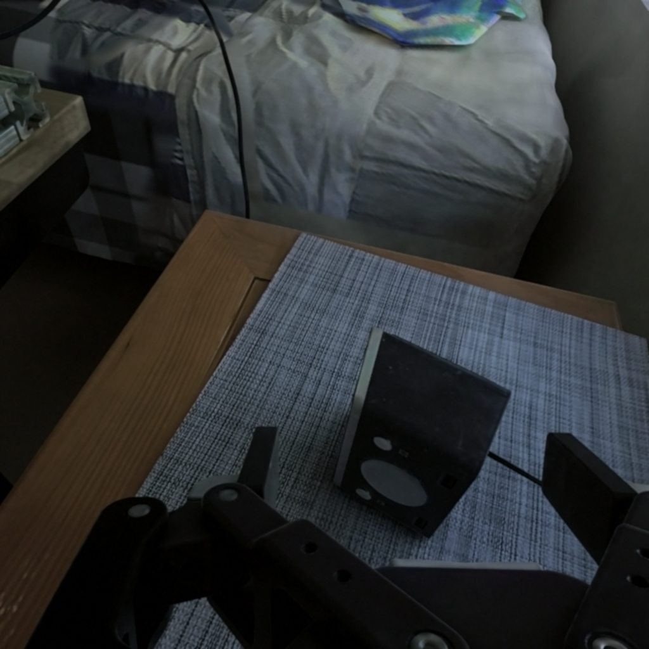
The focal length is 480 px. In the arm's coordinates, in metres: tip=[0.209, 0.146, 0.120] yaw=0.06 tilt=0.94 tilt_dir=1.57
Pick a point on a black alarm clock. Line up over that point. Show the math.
Black alarm clock: at (398, 423)
Spot straight below the gripper: (347, 566)
Gap right in the image: about 0.013 m
Gap up in the image: about 0.040 m
Image right, in the arm's axes = (cos(yaw), sin(yaw)) = (cos(0.06), sin(0.06)) = (0.998, 0.060)
Image up, in the arm's axes = (-sin(yaw), cos(yaw)) = (-0.060, 0.998)
Move = gap right * image right + gap up * image up = 0.013 * (0.998, 0.060) + 0.040 * (-0.060, 0.998) = (0.011, 0.041) m
Target = tip + move = (0.209, 0.146) + (0.011, 0.041) = (0.220, 0.187) m
Distance to move = sqrt(0.011^2 + 0.041^2) = 0.042 m
Already lined up (within 0.02 m)? 0.042 >= 0.02, so no
